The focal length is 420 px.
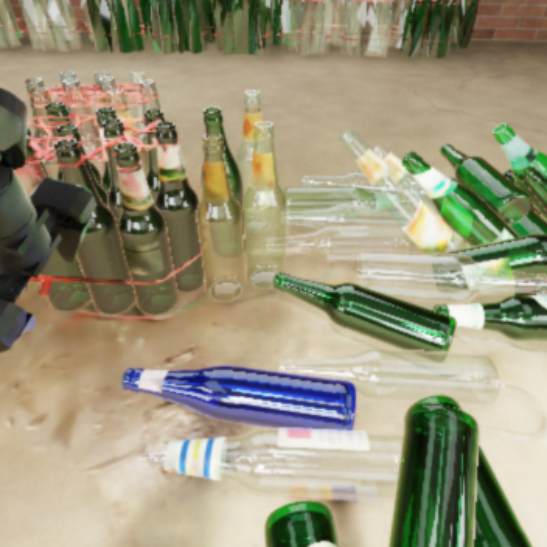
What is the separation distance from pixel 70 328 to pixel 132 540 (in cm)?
31.5

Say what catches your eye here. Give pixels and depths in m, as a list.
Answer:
- clear bottle (254, 459): 0.425 m
- blue bottle (246, 393): 0.481 m

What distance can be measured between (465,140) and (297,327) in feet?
2.949

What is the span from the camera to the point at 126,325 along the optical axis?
2.097ft

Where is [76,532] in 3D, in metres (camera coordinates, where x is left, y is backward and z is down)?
(0.188, -0.435, 0.244)

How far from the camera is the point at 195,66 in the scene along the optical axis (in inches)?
72.13

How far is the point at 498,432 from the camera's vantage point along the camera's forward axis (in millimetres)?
505

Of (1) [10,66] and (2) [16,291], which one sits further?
(1) [10,66]

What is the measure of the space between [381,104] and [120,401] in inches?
51.32

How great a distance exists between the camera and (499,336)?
61.8cm

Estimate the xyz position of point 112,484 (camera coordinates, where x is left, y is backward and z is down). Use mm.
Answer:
(167, -468, 216)

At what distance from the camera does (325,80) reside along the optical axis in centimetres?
167.8

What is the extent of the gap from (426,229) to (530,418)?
0.980 ft

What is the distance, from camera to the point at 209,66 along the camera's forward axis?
1.835 meters

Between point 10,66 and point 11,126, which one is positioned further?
point 10,66

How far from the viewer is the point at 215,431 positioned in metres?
0.511

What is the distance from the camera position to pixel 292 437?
437mm

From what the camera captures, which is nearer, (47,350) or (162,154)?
(162,154)
